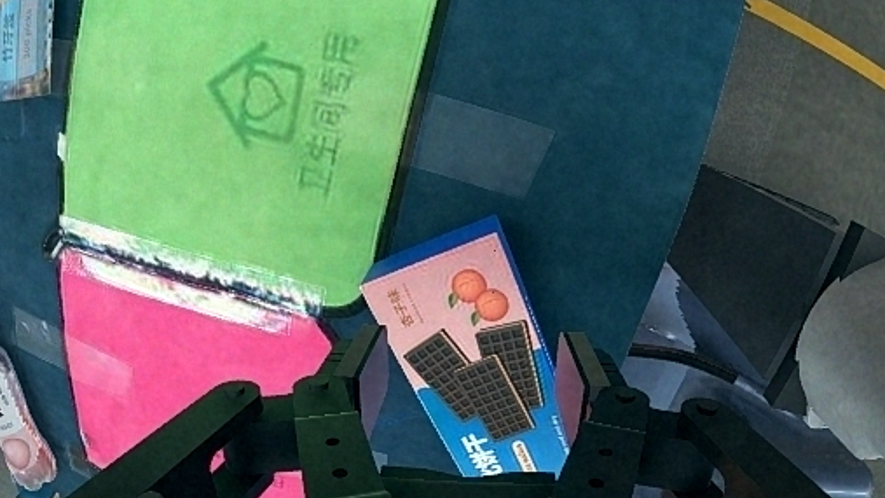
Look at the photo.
<question>Gripper-to-clear small jar at 20,28 alignment offset, please.
(A) right: 0.35 metres, up: 0.17 metres
(B) left: 0.35 metres, up: 0.17 metres
(C) right: 0.35 metres, down: 0.17 metres
(D) left: 0.35 metres, down: 0.17 metres</question>
<answer>(B) left: 0.35 metres, up: 0.17 metres</answer>
<question>What move in the plane at right angles to the fingers makes the tool tip face the surface at 404,2 head-on?
(A) right: 0.05 metres, down: 0.15 metres
(B) right: 0.05 metres, up: 0.15 metres
(C) left: 0.05 metres, down: 0.15 metres
(D) left: 0.05 metres, up: 0.15 metres</question>
<answer>(D) left: 0.05 metres, up: 0.15 metres</answer>
<question>Looking at the image, is the green mat at 201,67 situated on the gripper's left or right?
(A) left
(B) right</question>
<answer>(A) left</answer>
<question>lateral offset of the surface at 425,137 from the end effector's fingertips.
(A) right: 0.03 metres
(B) left: 0.03 metres</question>
<answer>(B) left: 0.03 metres</answer>
<question>what's the forward distance to the clear small jar at 20,28 from the fingertips along the tool axis
(A) 0.08 metres
(B) 0.16 metres</question>
<answer>(B) 0.16 metres</answer>
<question>How far forward until the jaws are level with the green mat at 201,67?
(A) 0.39 metres
(B) 0.20 metres</question>
<answer>(B) 0.20 metres</answer>
